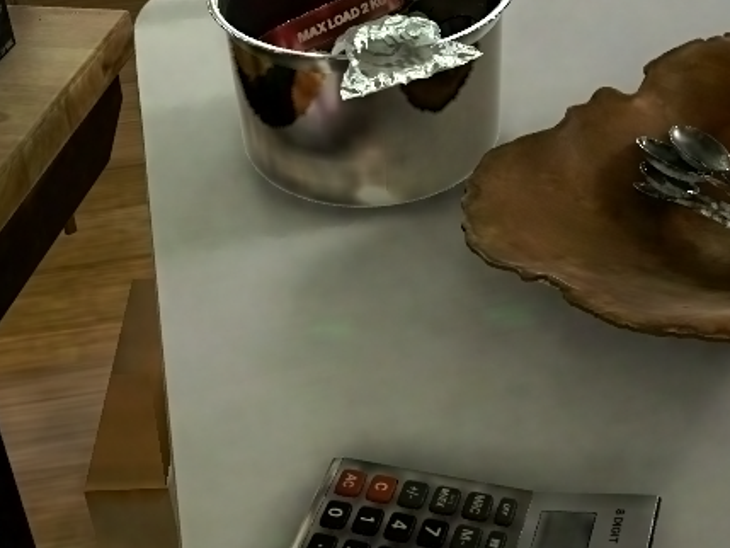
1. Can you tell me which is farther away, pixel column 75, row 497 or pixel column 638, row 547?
pixel column 75, row 497
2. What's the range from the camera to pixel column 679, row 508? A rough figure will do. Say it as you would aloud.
fifty-six centimetres
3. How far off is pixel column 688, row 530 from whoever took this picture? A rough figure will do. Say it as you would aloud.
fifty-five centimetres
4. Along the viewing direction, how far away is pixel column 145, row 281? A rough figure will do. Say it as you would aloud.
one hundred sixty-six centimetres
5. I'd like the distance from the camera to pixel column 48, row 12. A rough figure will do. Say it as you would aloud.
ninety-three centimetres
